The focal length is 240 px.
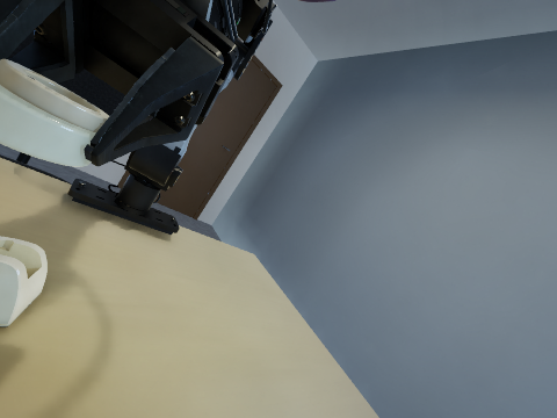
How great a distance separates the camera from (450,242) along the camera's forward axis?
1.43 m

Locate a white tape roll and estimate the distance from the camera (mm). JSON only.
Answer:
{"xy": [62, 137], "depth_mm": 94}

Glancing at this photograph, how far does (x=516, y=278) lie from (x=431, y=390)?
69.3 centimetres

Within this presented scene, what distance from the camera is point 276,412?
0.966ft

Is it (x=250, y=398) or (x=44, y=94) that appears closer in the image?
(x=44, y=94)

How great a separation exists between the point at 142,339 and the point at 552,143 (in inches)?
76.92

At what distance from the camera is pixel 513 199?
1.31 meters

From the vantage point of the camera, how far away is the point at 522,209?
4.176 ft

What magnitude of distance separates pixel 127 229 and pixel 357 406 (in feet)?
1.70

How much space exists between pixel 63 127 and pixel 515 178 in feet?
6.10

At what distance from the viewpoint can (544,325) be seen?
3.515 ft

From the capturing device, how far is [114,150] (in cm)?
11.5

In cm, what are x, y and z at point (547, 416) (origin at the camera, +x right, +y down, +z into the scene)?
(105.3, 81.6, 97.5)

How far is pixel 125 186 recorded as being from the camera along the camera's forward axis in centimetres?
45.1

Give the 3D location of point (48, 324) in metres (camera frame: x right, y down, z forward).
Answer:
(-0.219, 0.110, 0.224)

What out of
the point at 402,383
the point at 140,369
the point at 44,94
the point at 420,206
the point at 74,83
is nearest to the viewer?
the point at 44,94

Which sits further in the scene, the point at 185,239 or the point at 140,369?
the point at 185,239

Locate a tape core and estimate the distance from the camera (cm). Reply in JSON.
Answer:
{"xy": [69, 112], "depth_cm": 9.3}

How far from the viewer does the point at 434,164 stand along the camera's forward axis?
1.67m
